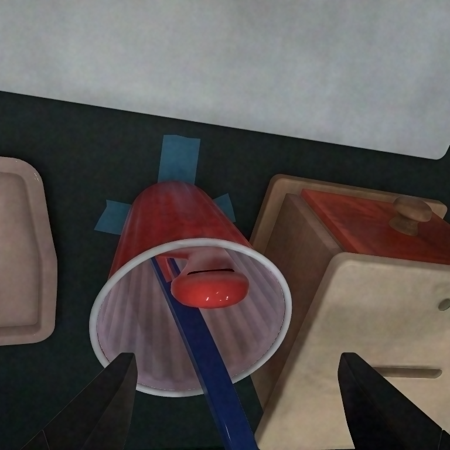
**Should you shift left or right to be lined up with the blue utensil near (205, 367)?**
Left

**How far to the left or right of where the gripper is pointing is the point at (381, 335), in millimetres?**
Right by 85 mm

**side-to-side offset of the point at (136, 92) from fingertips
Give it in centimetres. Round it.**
Left by 6 cm

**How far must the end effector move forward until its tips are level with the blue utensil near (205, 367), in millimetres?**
Around 62 mm

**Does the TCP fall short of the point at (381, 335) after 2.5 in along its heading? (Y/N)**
Y

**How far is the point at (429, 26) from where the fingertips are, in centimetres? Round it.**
Around 25 cm

